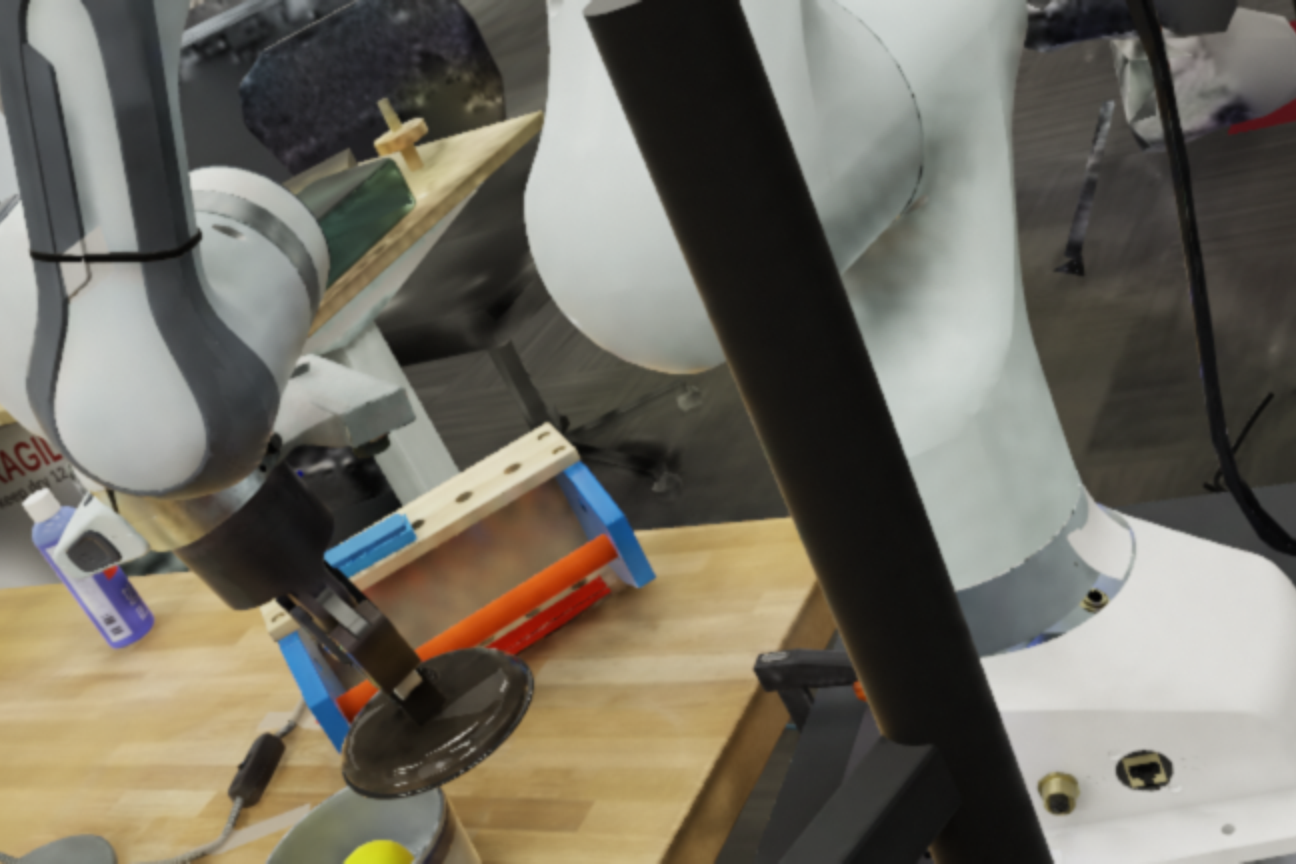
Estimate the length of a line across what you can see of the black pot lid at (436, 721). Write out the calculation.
Real size: about 12.3 cm
Edges: (346, 782), (525, 662)
Size in pixels = sqrt((525 - 346)^2 + (782 - 662)^2) = 216 px
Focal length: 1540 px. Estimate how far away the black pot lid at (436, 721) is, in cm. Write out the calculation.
Depth = focal length * real size / size in pixels = 1540 * 12.3 / 216 = 87.7 cm
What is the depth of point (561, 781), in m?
0.995
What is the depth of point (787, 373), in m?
0.307
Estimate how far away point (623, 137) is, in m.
0.497
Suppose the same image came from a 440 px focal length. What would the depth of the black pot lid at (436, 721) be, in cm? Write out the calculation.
Depth = focal length * real size / size in pixels = 440 * 12.3 / 216 = 25.1 cm
